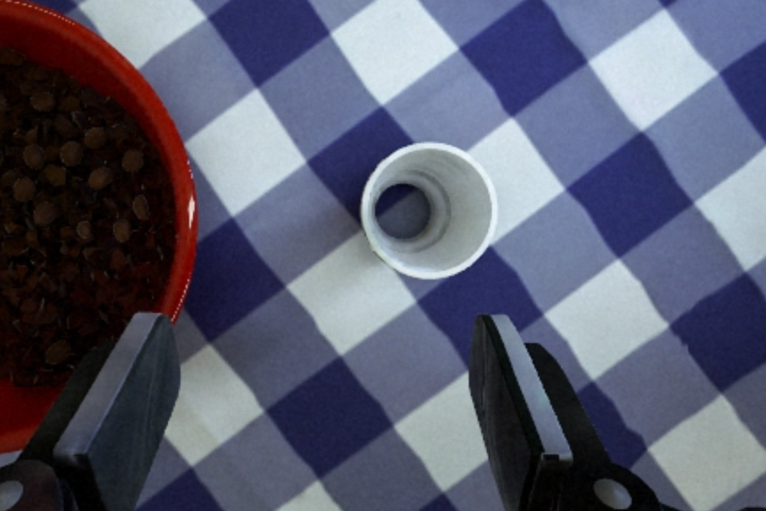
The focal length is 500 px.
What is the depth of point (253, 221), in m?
0.233
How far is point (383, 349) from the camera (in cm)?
23.3
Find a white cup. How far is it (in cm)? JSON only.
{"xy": [460, 179], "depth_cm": 18.4}
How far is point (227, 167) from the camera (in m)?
0.232
